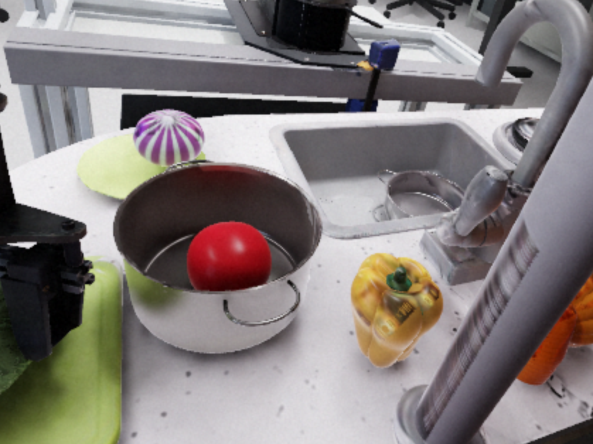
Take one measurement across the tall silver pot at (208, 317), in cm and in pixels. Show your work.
True size ≈ 10.9 cm
Edge pixels: (113, 228), (308, 281)
Apparent size = √((308 − 113)² + (281 − 228)²) = 202 px
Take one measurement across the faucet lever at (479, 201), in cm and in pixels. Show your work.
True size ≈ 2.1 cm
Edge pixels: (464, 194), (495, 209)
Apparent size = √((495 − 464)² + (209 − 194)²) = 34 px
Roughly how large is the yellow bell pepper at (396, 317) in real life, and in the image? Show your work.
True size ≈ 5.7 cm
Edge pixels: (396, 257), (396, 360)
Apparent size = 360 − 257 = 103 px
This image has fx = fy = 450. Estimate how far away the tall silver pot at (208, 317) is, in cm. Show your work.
Distance from the camera = focal length × true size ÷ apparent size = 450 × 10.9 ÷ 202 = 24.3 cm
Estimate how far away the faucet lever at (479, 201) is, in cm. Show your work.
Distance from the camera = focal length × true size ÷ apparent size = 450 × 2.1 ÷ 34 = 27.8 cm
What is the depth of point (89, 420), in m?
0.20
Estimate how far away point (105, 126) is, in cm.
138.8
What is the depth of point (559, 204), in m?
0.14
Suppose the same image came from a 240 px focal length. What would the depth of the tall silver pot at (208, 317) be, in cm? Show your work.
Distance from the camera = focal length × true size ÷ apparent size = 240 × 10.9 ÷ 202 = 13.0 cm
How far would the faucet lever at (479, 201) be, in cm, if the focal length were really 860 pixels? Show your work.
Distance from the camera = focal length × true size ÷ apparent size = 860 × 2.1 ÷ 34 = 53.1 cm
